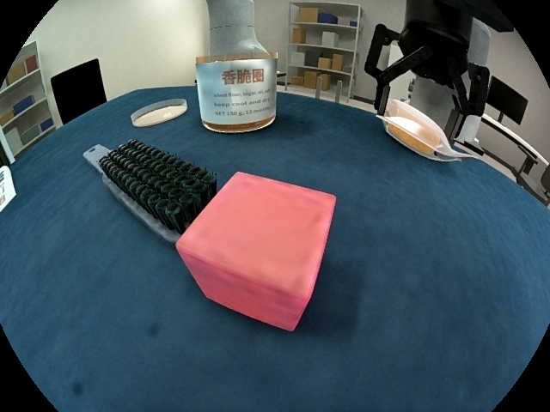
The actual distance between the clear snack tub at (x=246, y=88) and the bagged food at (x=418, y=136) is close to 159 mm.
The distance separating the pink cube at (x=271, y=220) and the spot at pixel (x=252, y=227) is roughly 6 mm.
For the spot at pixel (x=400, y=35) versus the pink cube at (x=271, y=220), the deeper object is the spot at pixel (x=400, y=35).
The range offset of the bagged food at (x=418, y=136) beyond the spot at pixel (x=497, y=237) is 57 mm.
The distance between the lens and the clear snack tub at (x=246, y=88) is 153 mm.
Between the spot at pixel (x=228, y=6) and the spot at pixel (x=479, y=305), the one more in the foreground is the spot at pixel (x=479, y=305).
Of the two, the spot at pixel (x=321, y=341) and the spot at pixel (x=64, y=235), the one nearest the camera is the spot at pixel (x=321, y=341).
